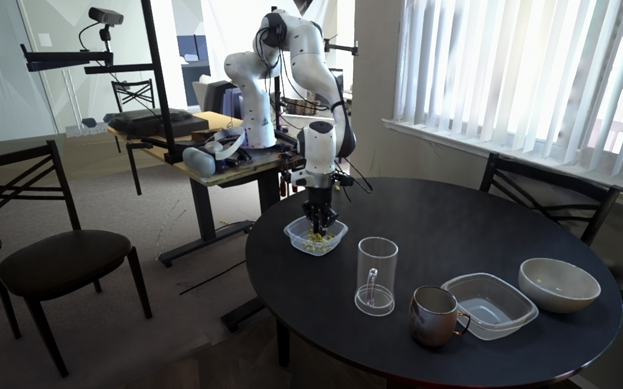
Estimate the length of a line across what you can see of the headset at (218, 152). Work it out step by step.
Actual span ≈ 24.8 cm
Endpoints: (188, 168), (244, 139)
Span in pixels = √((244 - 188)² + (168 - 139)²) = 63 px
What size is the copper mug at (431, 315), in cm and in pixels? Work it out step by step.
Actual span ≈ 11.1 cm
Endpoints: (409, 326), (457, 303)
Span in pixels = √((457 - 409)² + (326 - 303)²) = 53 px
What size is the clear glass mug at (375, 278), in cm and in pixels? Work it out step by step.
Actual span ≈ 18.3 cm
Endpoints: (373, 316), (378, 237)
Span in pixels = √((378 - 373)² + (316 - 237)²) = 79 px
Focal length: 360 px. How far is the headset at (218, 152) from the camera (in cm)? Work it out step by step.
Depth = focal length × actual span / span in pixels = 360 × 24.8 / 63 = 141.7 cm
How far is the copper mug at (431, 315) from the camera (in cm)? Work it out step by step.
Depth = focal length × actual span / span in pixels = 360 × 11.1 / 53 = 75.4 cm
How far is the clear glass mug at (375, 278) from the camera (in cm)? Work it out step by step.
Depth = focal length × actual span / span in pixels = 360 × 18.3 / 79 = 83.4 cm
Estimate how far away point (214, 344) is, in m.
1.69
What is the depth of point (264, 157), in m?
1.56
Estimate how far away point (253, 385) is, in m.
1.49
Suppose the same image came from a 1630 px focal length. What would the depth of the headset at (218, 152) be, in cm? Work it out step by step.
Depth = focal length × actual span / span in pixels = 1630 × 24.8 / 63 = 641.7 cm
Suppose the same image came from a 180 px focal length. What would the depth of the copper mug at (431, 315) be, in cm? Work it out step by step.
Depth = focal length × actual span / span in pixels = 180 × 11.1 / 53 = 37.7 cm
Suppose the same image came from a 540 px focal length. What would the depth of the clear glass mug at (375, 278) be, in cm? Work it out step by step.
Depth = focal length × actual span / span in pixels = 540 × 18.3 / 79 = 125.1 cm
